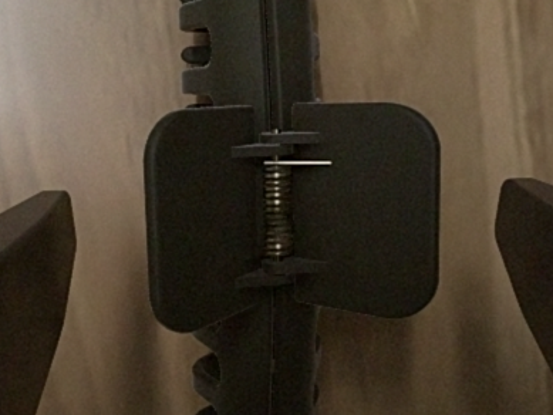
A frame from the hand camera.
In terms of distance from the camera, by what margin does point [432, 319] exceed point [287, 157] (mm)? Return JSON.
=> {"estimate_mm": 52}
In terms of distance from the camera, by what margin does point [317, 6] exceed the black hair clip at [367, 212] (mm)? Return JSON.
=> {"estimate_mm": 42}
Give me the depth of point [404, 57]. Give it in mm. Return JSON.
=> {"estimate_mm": 160}
